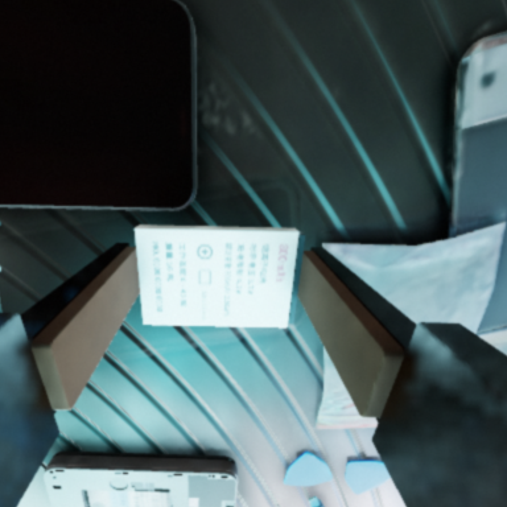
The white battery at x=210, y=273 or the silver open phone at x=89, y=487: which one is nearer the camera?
the white battery
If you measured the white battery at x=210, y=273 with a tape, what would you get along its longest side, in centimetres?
about 5.1 cm
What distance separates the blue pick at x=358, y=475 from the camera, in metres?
about 0.163 m
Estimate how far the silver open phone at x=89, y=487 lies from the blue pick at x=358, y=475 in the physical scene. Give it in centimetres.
about 16.1 cm
